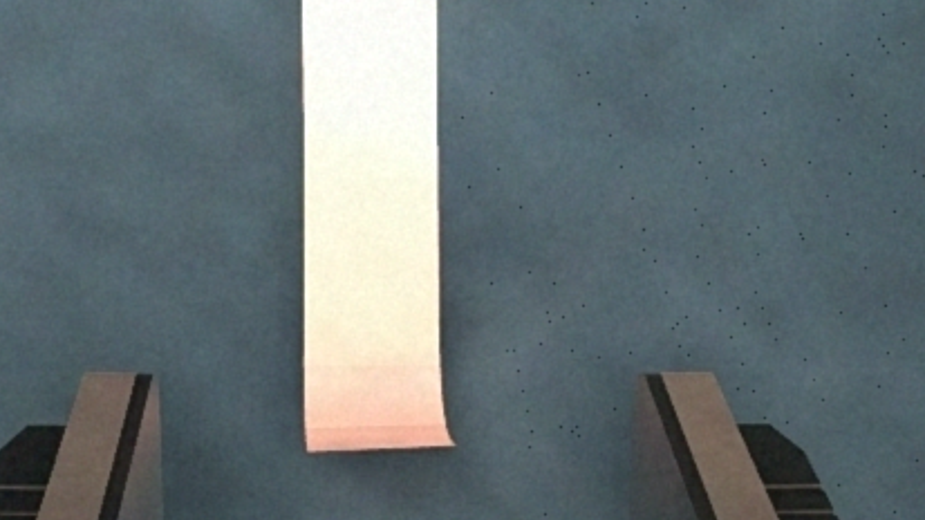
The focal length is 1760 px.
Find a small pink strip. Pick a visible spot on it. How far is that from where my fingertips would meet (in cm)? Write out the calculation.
Where the fingertips would meet: pixel (397, 481), depth ~ 16.9 cm
Small pink strip: pixel (370, 370), depth ~ 19.4 cm
Ahead = object depth - fingertip depth = 19.4 - 16.9 = 2.5 cm
Right of the fingertips ~ -0.2 cm
Down from the fingertips ~ -0.5 cm
Distance = sqrt(ahead**2 + right**2 + down**2) = sqrt(2.5**2 + (-0.2)**2 + (-0.5)**2) = 2.6 cm
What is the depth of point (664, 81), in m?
0.199
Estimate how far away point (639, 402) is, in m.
0.170
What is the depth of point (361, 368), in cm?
19.4
